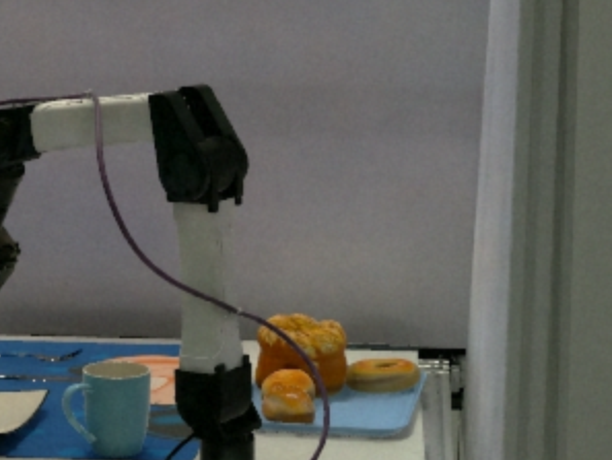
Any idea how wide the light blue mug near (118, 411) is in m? 0.1 m
